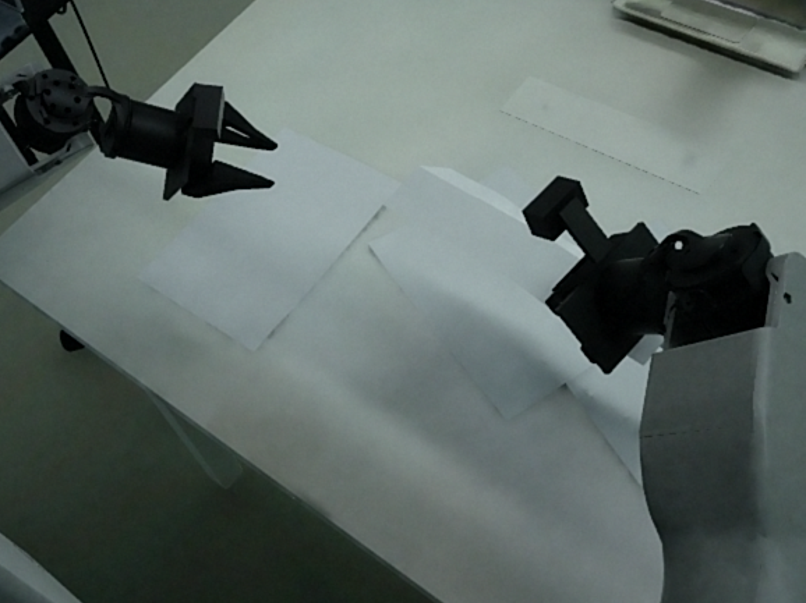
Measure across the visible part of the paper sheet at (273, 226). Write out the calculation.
Actual size ≈ 29.5 cm
Edge pixels: (194, 314), (340, 153)
Size in pixels = √((340 − 194)² + (314 − 153)²) = 217 px
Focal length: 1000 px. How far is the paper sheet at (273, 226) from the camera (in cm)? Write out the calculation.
Depth = focal length × actual size ÷ size in pixels = 1000 × 29.5 ÷ 217 = 135.9 cm
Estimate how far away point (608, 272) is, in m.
0.75
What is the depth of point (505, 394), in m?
1.10
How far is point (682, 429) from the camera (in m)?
0.60
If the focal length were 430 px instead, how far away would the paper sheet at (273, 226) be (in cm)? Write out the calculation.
Depth = focal length × actual size ÷ size in pixels = 430 × 29.5 ÷ 217 = 58.5 cm
